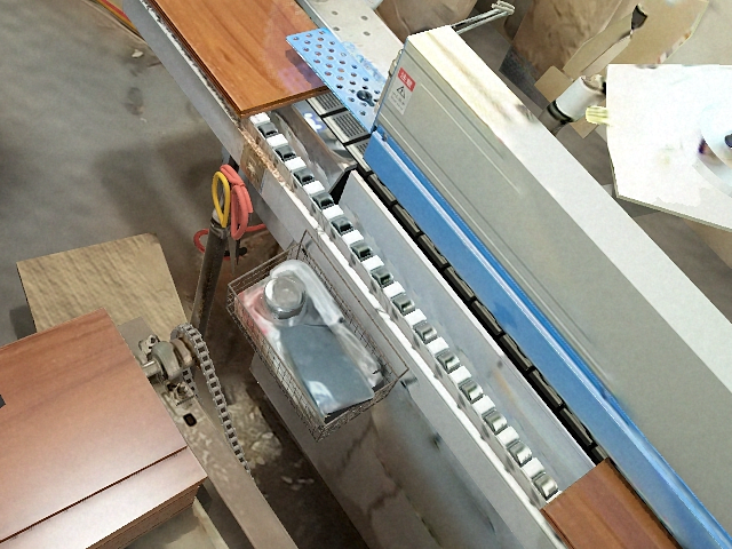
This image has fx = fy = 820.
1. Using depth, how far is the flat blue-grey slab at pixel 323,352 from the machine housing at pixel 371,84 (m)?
Approximately 0.43m.
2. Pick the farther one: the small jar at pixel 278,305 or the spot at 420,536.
The spot at 420,536.
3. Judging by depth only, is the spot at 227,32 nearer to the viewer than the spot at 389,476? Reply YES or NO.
YES.
